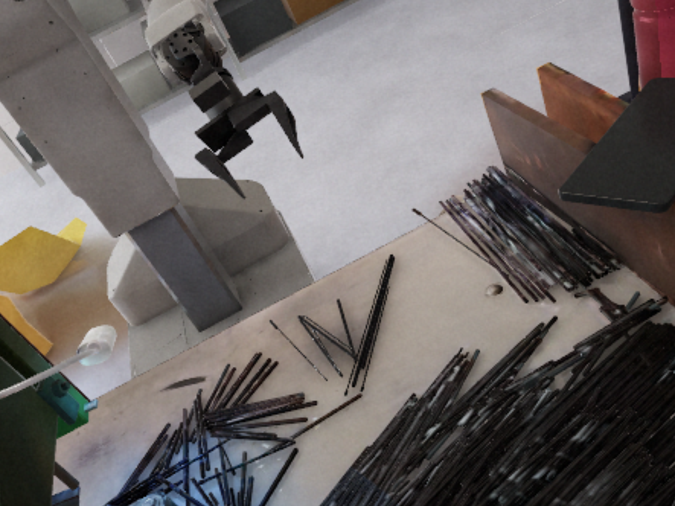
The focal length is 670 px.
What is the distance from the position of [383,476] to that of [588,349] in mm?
198

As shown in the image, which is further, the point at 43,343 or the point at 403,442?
the point at 43,343

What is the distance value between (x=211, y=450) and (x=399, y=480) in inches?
7.57

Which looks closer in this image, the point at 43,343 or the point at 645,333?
the point at 645,333

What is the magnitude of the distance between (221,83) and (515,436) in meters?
0.520

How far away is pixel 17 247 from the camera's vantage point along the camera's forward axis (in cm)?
240.0

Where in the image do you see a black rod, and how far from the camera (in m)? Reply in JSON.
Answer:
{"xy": [363, 352], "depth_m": 0.653}

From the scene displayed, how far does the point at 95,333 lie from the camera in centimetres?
51.7

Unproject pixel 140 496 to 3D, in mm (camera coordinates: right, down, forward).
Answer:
(-183, 227, 623)

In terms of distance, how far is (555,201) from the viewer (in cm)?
68.0

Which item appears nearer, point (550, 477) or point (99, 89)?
point (550, 477)

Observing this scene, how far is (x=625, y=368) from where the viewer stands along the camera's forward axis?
52.9 centimetres

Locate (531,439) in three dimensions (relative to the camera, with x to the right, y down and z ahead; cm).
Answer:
(14.8, 14.3, 51.3)

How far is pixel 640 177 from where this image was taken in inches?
19.72

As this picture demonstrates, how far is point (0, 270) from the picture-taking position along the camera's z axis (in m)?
2.361

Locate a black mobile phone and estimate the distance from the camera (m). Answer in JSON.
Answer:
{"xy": [619, 176], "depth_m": 0.510}

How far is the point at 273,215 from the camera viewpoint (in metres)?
1.721

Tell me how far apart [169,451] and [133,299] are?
1114mm

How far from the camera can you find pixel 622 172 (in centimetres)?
51.2
